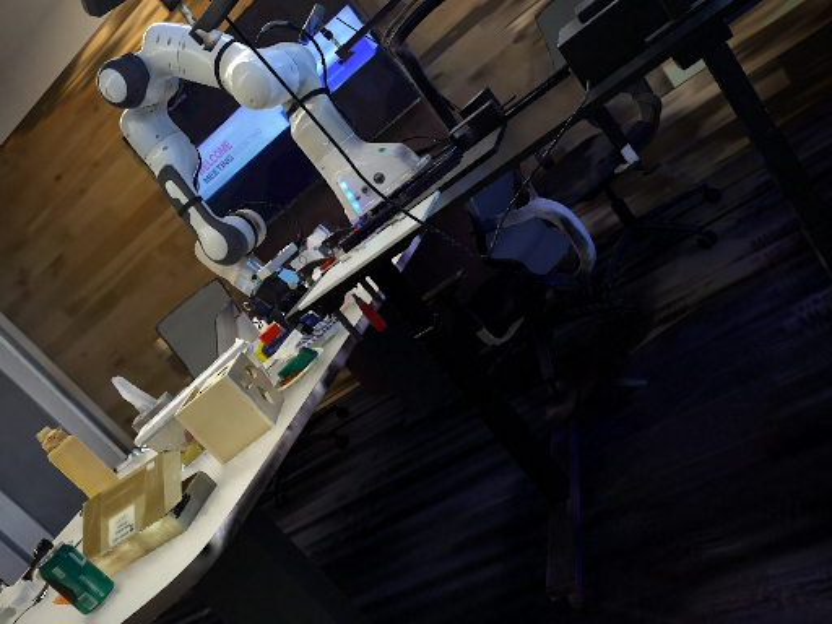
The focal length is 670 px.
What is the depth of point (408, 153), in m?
1.410
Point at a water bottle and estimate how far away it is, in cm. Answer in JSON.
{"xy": [80, 457], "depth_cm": 188.8}
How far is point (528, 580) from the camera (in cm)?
166.0
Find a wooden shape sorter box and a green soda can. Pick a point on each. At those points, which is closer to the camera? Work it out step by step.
Wooden shape sorter box: pixel (223, 434), depth ≈ 133.3 cm
Green soda can: pixel (59, 564), depth ≈ 109.7 cm
Depths: 109.7 < 133.3
Closer: green soda can
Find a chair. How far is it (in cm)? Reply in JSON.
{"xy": [587, 181], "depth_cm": 237.3}
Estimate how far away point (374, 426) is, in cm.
323.4
